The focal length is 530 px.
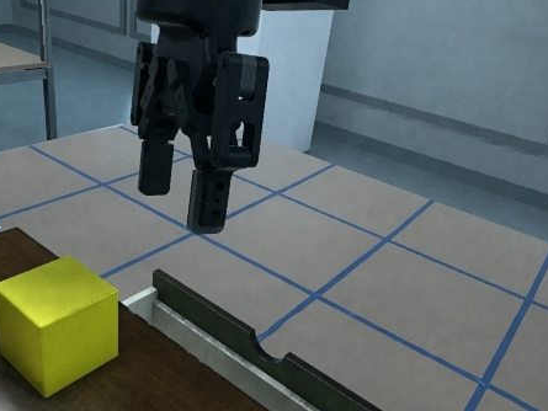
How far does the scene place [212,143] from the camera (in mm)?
281

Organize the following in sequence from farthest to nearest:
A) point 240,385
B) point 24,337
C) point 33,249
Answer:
point 240,385 > point 33,249 > point 24,337

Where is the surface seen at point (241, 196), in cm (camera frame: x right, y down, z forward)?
(-6.3, -1.8, 102.9)

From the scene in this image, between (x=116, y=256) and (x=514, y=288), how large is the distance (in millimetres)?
623

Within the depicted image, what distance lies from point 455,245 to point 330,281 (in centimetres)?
28.9

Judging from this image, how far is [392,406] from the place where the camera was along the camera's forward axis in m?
0.599

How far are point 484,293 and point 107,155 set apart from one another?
2.542 ft

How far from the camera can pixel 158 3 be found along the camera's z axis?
0.286 m

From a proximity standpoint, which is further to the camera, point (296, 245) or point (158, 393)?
point (296, 245)

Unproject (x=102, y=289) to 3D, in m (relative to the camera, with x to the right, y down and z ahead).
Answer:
(-0.097, 0.048, 0.296)

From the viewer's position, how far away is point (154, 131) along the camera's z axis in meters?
0.368

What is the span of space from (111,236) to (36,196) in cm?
19.3

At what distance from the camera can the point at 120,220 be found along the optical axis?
0.881 metres

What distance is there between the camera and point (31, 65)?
171.2 cm

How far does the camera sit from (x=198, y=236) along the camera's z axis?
0.870 m

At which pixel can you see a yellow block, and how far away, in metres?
[49,343], 0.271 metres

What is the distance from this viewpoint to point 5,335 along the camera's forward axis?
294mm

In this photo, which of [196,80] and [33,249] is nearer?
[196,80]
